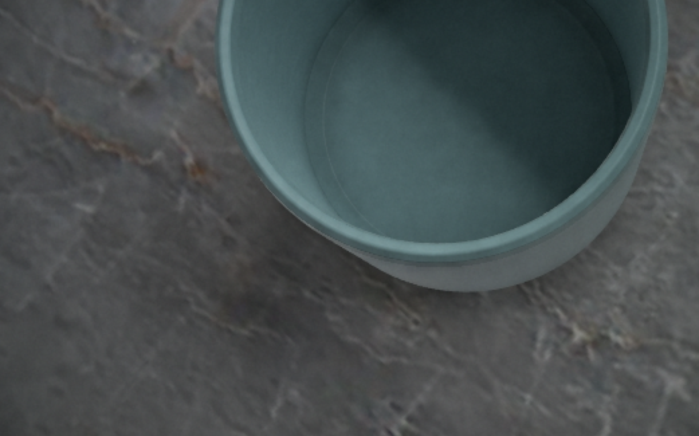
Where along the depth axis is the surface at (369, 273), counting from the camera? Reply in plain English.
In this image, the depth of the surface at (369, 273) is roughly 39.6 cm.

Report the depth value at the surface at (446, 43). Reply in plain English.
In this image, the depth of the surface at (446, 43) is roughly 39.6 cm.

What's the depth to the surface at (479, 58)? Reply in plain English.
The estimated depth of the surface at (479, 58) from the camera is 39.5 cm.

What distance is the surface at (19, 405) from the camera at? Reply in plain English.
As far as I can tell, the surface at (19, 405) is 40.1 cm from the camera.

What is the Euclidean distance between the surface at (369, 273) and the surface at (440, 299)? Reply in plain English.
distance from the surface at (369, 273) to the surface at (440, 299) is roughly 1.5 cm

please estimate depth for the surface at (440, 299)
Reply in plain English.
Relative to the camera, the surface at (440, 299) sits at a depth of 39.3 cm.

